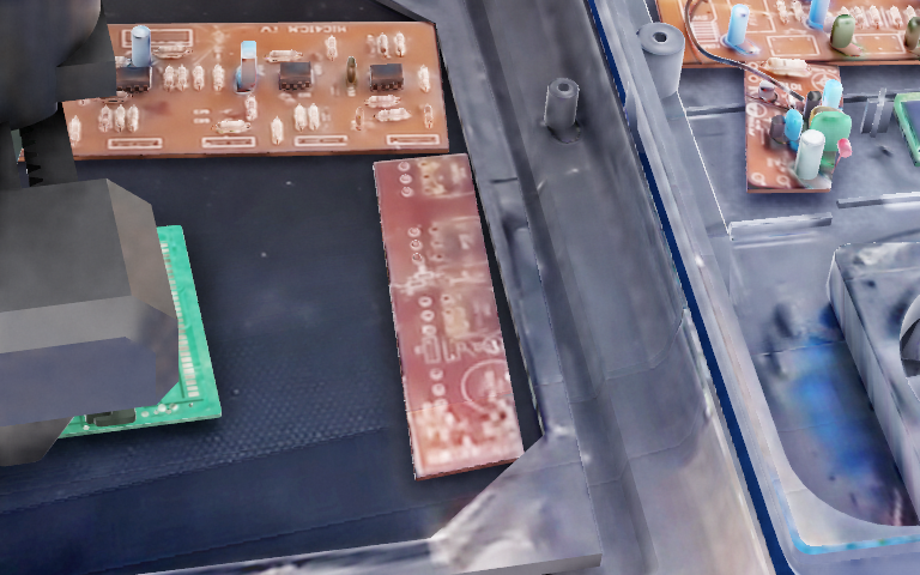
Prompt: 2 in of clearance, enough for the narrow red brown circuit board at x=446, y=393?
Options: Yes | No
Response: Yes

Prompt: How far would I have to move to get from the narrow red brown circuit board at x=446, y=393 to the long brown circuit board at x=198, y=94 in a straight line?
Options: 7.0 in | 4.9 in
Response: 4.9 in

